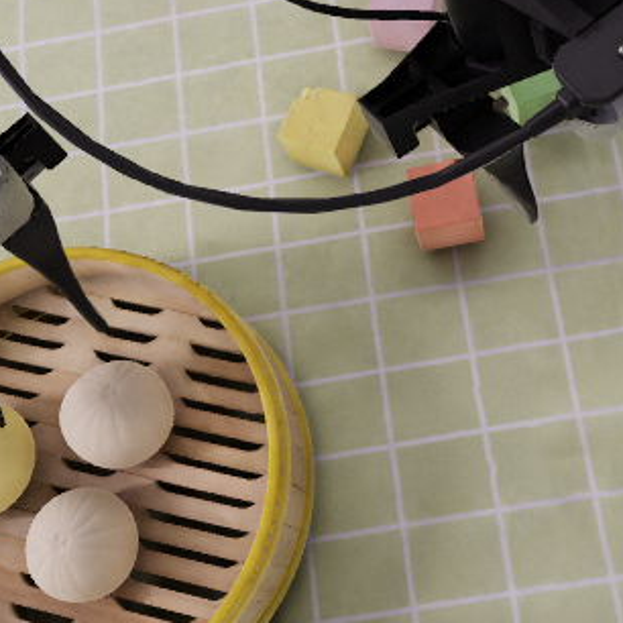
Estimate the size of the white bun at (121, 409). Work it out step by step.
Physical span ≈ 5.2 cm
Endpoints: (77, 454), (157, 374)
Apparent span = √((157 - 77)² + (454 - 374)²) = 113 px
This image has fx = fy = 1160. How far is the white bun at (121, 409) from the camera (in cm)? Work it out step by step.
Depth = focal length × physical span / apparent span = 1160 × 5.2 / 113 = 53.4 cm
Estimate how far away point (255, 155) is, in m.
0.65
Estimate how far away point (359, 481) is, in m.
0.58
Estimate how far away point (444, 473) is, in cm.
57.7
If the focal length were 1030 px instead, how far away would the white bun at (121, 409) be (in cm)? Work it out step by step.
Depth = focal length × physical span / apparent span = 1030 × 5.2 / 113 = 47.4 cm
